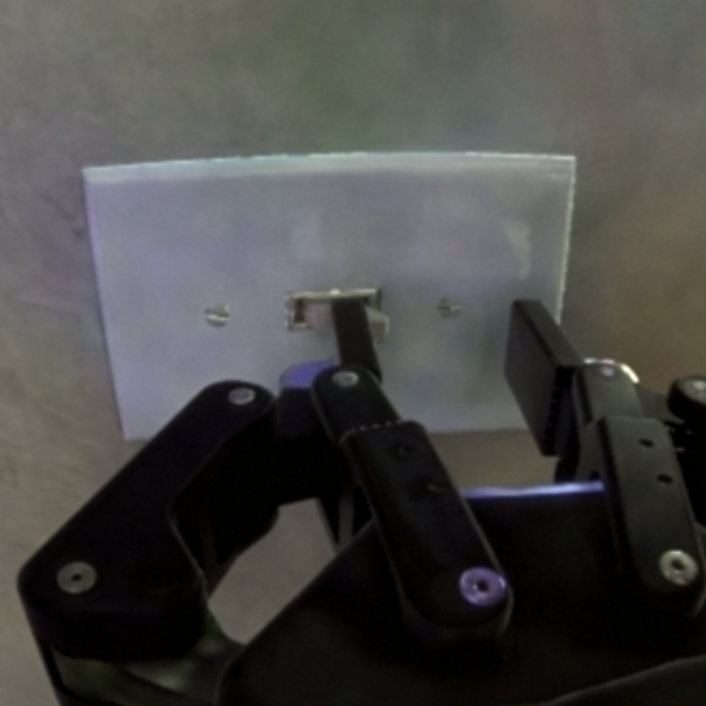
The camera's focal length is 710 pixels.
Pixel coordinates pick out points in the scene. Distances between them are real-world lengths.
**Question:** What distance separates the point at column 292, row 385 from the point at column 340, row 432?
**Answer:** 2.6 cm

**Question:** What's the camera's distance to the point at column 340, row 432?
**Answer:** 11.1 cm

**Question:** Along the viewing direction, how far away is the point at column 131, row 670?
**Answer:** 7.7 cm

